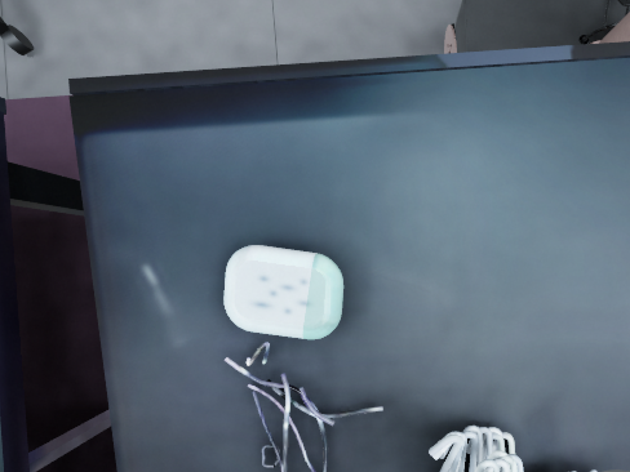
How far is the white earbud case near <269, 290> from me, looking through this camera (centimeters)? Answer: 22.4 centimeters
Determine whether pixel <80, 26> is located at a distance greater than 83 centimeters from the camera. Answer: Yes
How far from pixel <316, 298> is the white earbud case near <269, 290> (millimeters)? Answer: 24 millimeters
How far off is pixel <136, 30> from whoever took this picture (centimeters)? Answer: 110.1 centimeters
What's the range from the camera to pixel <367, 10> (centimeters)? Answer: 100.2 centimeters
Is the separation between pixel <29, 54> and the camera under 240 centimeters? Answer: Yes
